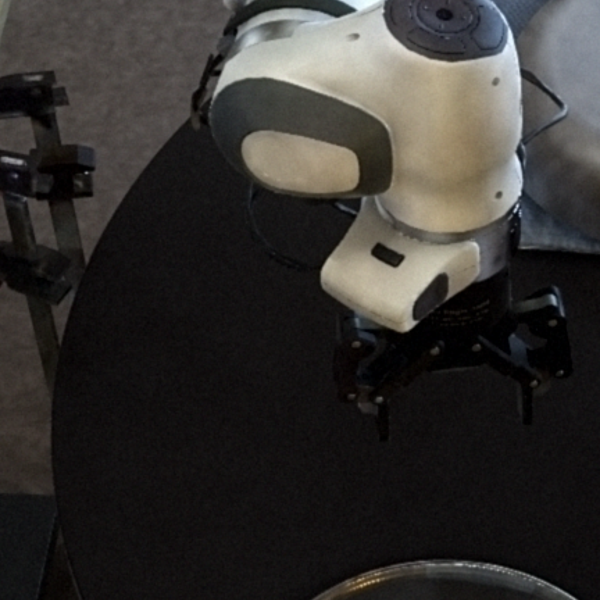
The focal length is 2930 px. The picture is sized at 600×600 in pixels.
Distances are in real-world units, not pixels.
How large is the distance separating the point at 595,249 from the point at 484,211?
0.487 metres

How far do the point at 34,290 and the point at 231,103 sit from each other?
0.558 meters

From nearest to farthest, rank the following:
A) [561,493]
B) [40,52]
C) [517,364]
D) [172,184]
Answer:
[517,364]
[561,493]
[172,184]
[40,52]

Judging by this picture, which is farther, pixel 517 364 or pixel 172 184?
pixel 172 184

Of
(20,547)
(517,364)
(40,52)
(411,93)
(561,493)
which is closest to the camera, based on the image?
(411,93)

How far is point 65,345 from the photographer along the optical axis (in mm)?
2165

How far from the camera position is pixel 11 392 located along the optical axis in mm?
3127

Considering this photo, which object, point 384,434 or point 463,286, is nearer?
point 463,286

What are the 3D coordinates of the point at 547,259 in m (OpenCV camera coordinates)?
(0.185, -0.031, 2.193)

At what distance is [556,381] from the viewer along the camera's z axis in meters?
2.111

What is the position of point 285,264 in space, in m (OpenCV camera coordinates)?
(-0.009, -0.022, 1.792)

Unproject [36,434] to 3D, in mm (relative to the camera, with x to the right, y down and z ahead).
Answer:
(-277, 141, 3085)

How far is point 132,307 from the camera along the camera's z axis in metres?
2.186

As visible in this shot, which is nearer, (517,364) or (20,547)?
(517,364)

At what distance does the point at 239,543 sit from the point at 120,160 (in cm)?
137.5

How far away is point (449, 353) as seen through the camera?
6.035 feet

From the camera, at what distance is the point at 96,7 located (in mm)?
3534

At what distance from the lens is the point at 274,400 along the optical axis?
6.940ft

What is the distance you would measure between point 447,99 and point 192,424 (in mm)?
525

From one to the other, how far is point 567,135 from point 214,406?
13.00 inches

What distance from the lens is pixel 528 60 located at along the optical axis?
2.220 meters

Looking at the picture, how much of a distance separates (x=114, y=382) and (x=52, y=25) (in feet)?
4.738

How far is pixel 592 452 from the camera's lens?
2.064 m
